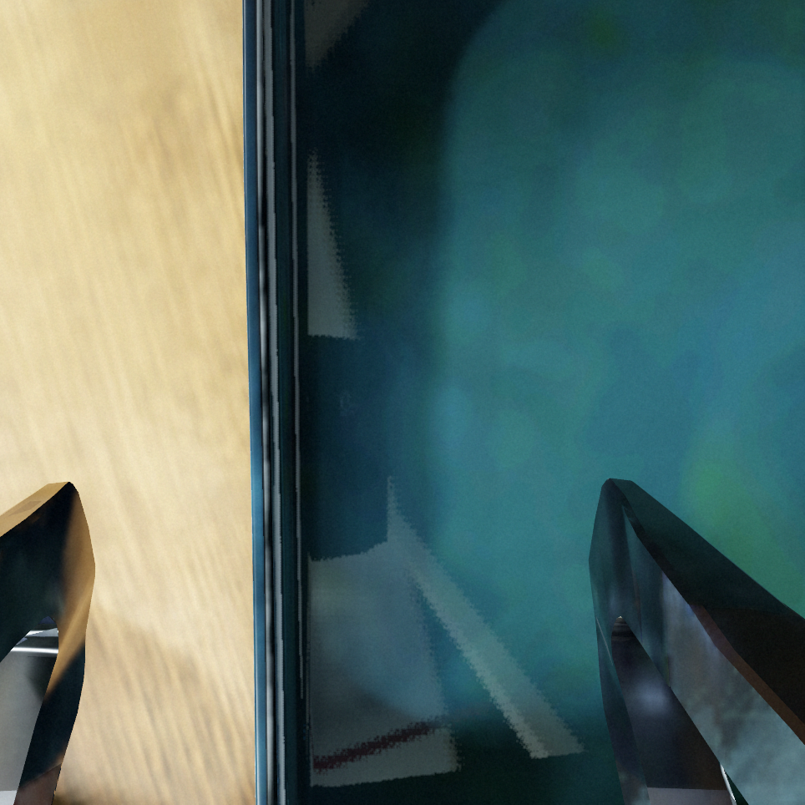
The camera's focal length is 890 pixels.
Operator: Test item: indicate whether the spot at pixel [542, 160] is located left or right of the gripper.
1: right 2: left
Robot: 1
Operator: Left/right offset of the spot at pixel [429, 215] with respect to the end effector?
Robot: 13 mm to the right
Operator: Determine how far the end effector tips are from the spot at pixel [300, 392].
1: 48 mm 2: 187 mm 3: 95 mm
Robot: 1
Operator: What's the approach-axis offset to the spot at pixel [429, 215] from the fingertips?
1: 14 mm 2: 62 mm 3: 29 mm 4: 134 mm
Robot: 2
